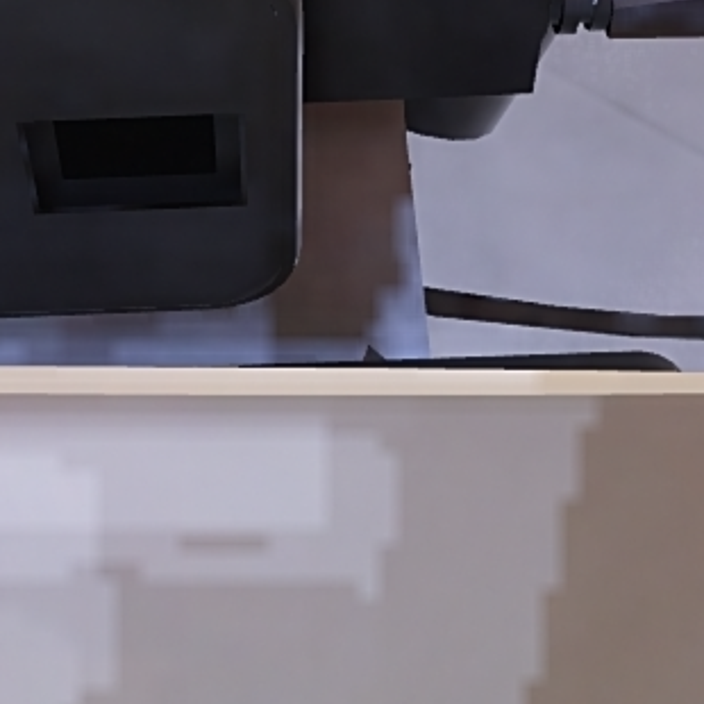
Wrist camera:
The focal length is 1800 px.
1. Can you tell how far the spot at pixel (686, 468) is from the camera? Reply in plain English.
The z-distance from the camera to the spot at pixel (686, 468) is 0.062 m.
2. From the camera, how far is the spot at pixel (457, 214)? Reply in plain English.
The distance from the camera to the spot at pixel (457, 214) is 0.515 m.
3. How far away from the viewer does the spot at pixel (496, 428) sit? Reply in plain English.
Relative to the camera, the spot at pixel (496, 428) sits at a depth of 0.061 m.
